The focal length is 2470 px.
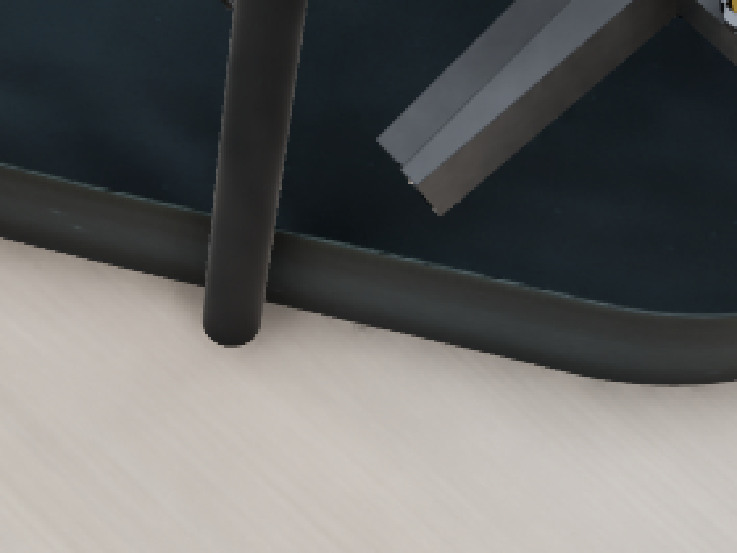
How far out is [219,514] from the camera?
492 millimetres

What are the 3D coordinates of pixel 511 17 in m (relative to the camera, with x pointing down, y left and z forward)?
(-0.047, -0.026, 0.452)

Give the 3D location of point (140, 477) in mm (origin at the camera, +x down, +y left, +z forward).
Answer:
(40, 46, 495)

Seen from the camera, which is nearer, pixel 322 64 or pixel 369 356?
pixel 369 356

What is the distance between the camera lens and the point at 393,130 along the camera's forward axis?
452 mm

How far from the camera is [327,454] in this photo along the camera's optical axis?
0.501 m

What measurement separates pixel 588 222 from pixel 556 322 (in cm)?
4.2

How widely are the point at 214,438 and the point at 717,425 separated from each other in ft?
0.341

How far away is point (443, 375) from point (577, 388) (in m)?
0.028

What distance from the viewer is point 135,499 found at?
49.2cm

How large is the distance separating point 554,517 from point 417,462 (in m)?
0.030

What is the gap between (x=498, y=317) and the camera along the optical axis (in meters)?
0.501

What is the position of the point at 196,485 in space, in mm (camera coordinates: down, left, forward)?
(42, 35, 495)

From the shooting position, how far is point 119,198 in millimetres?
492

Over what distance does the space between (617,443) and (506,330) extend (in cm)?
3.3

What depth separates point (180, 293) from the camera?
0.517 m

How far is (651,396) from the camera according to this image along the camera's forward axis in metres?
0.515

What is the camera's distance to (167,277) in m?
0.516

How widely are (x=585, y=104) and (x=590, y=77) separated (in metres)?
0.086
